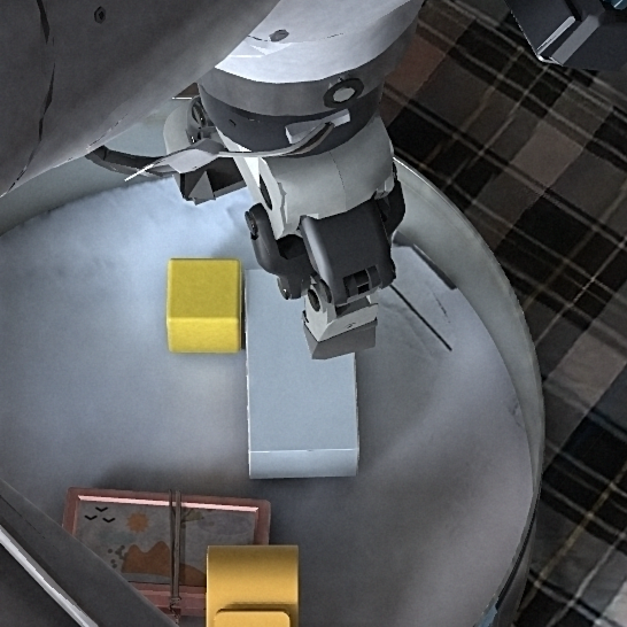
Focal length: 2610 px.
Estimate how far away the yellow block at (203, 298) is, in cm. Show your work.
Real span ≈ 3.6 cm
Opposite edges: (203, 258), (203, 352)
Apparent span = 352 - 258 = 94 px
Depth = focal length × real span / apparent span = 2610 × 3.6 / 94 = 100.0 cm
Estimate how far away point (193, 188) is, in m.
0.882
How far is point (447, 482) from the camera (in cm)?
96.9
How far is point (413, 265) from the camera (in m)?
1.004
